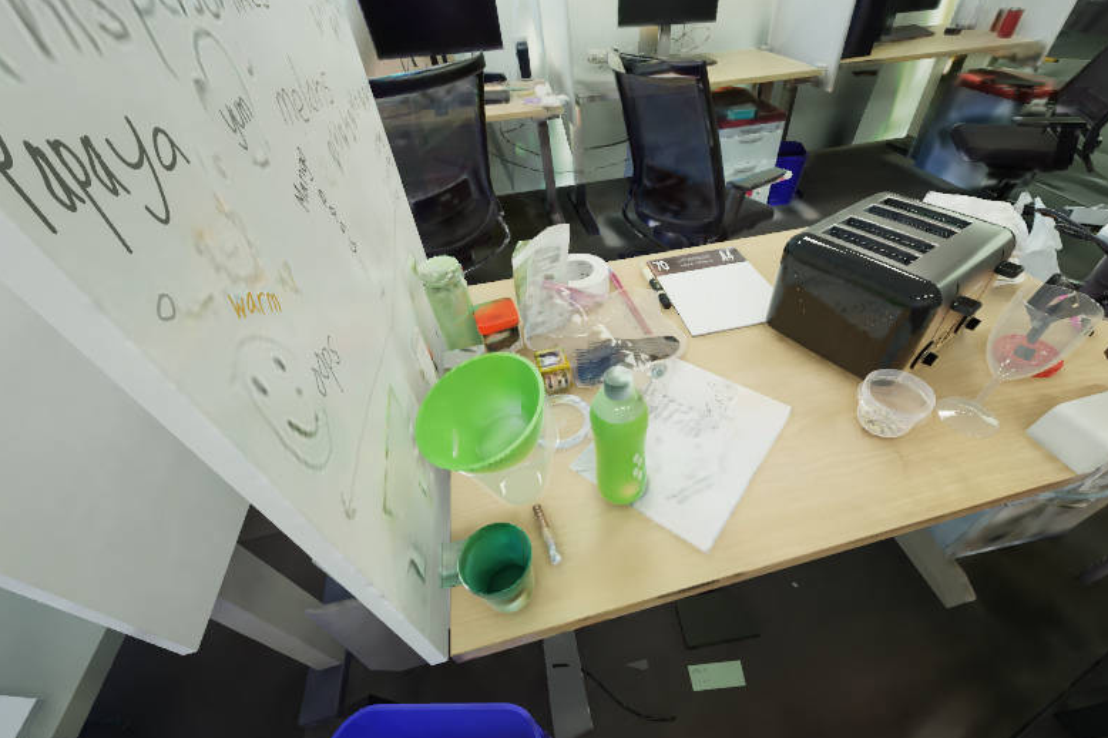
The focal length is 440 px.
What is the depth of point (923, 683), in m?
1.042
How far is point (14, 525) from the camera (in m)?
0.411
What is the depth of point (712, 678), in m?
1.066
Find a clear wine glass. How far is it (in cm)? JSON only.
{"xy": [1031, 319], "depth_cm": 51.0}
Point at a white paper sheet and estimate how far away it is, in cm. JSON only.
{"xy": [682, 462], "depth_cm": 62.5}
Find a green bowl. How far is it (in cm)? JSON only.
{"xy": [469, 393], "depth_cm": 54.0}
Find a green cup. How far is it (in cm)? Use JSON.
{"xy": [507, 567], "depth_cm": 52.9}
